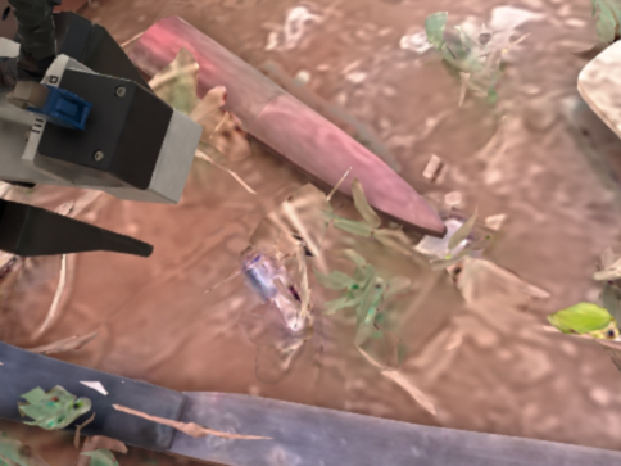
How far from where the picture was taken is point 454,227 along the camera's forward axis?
56.9 centimetres

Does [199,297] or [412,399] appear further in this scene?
[199,297]

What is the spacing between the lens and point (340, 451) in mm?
516

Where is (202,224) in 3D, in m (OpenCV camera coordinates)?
(-0.059, -0.005, 0.600)

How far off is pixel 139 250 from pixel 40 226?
61mm

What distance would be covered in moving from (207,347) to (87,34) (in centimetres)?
19.7

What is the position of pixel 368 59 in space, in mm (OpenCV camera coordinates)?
(33, -98, 632)

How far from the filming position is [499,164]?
23.07 inches

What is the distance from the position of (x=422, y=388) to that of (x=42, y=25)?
299mm

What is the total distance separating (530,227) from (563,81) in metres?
0.090

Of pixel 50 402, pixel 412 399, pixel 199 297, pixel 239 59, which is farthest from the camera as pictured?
pixel 239 59

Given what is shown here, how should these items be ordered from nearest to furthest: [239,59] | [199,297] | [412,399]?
1. [412,399]
2. [199,297]
3. [239,59]

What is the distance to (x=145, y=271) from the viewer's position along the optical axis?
58.4cm

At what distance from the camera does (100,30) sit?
0.423 meters

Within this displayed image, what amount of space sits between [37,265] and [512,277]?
0.245 m

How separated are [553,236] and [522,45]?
0.392ft

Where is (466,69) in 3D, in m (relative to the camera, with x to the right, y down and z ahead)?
(0.086, -0.090, 0.620)

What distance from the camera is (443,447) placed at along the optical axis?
0.517m

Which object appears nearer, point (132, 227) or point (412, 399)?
point (412, 399)

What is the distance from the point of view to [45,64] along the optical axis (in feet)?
1.052

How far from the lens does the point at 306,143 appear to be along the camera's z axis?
1.959 ft

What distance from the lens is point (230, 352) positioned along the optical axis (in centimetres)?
56.1

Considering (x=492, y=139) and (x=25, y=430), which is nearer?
(x=25, y=430)
